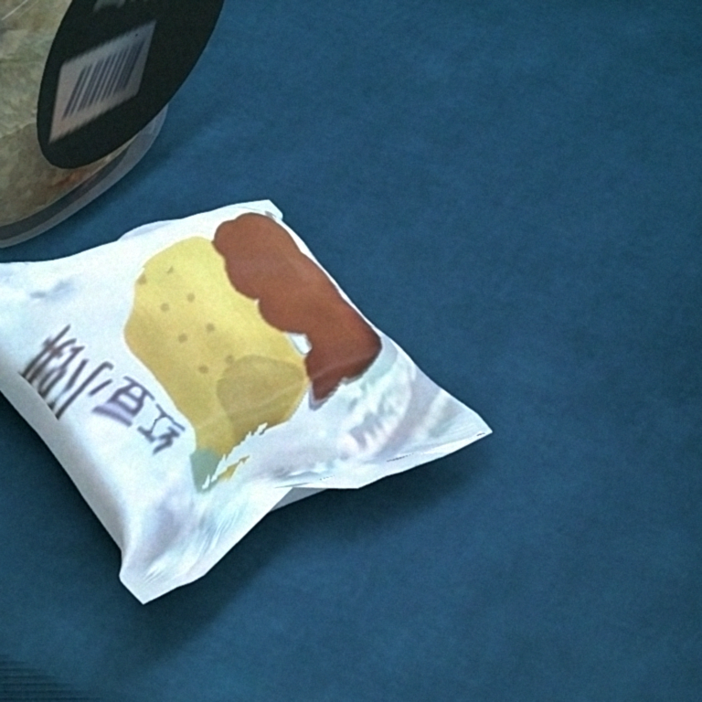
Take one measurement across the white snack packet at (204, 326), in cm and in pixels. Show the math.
Real size: about 7.0 cm
Opposite edges: (152, 223), (292, 502)
Size in the image = sqrt((292 - 152)^2 + (502 - 223)^2) = 312 px
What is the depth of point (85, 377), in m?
0.570
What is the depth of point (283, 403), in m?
0.567
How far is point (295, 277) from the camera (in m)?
0.595
